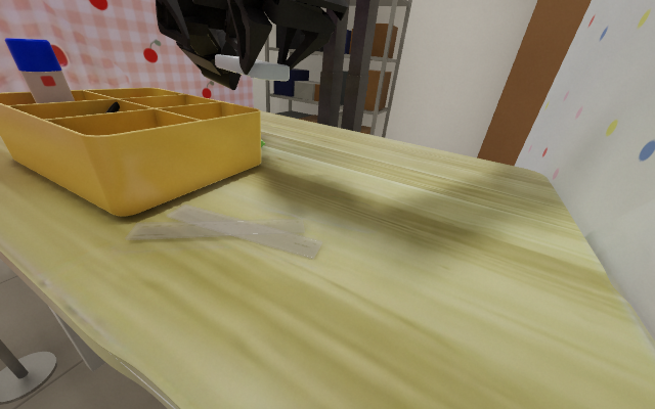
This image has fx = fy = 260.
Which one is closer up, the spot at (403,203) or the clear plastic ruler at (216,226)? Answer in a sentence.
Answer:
The clear plastic ruler at (216,226) is closer to the camera.
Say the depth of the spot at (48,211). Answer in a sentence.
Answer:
It's roughly 25.5cm from the lens.
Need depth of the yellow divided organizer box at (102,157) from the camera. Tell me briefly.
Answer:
Maybe 22.4cm.
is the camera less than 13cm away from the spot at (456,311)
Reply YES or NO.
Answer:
NO
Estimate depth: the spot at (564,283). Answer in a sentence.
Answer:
The depth is 22.9cm.
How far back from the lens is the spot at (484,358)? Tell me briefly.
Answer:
Looks like 16.2cm.
